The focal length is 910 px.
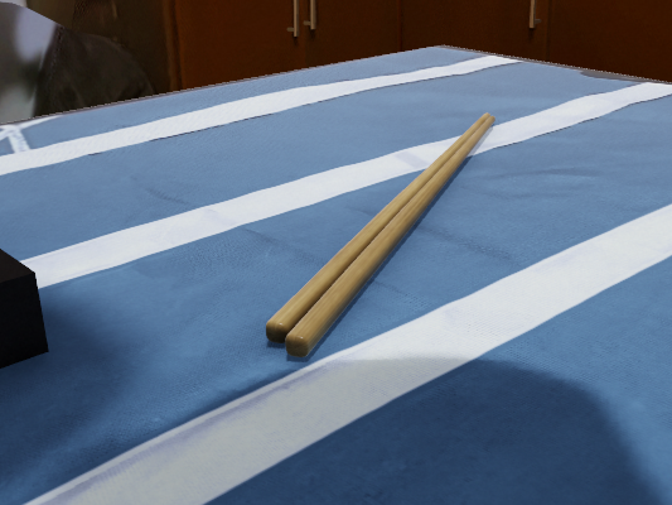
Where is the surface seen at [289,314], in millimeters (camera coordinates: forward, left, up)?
(273, 14, -19)

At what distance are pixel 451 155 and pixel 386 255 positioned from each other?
0.120 meters

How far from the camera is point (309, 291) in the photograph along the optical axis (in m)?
0.288

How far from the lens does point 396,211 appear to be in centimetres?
35.6

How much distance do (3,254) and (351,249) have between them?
0.372ft

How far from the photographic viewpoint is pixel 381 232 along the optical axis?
0.333 metres

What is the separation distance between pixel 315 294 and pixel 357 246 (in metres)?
0.040

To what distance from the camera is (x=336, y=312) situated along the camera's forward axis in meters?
0.280

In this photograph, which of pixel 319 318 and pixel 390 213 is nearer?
pixel 319 318

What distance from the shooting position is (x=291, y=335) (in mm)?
261

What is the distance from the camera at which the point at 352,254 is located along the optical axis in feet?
1.035

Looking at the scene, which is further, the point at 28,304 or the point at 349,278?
the point at 349,278

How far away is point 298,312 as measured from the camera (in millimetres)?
276

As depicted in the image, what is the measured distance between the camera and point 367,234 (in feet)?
1.088

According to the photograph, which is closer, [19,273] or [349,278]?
[19,273]

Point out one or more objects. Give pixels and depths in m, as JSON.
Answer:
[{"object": "tan wooden chopstick", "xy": [301, 333], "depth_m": 0.261}]

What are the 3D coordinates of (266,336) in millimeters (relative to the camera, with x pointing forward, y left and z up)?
(271, 21, -25)
